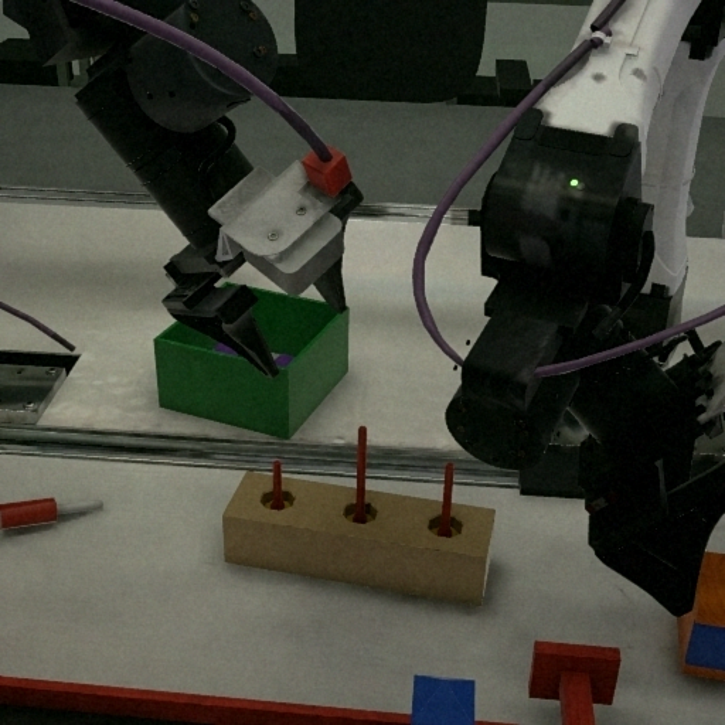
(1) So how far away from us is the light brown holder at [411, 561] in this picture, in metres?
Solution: 0.727 m.
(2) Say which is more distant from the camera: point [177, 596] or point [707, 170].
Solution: Point [707, 170].
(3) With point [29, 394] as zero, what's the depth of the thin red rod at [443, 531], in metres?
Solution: -0.201 m.
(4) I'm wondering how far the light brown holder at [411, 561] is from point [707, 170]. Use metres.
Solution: 1.148 m.
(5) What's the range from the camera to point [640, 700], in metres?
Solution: 0.663 m.
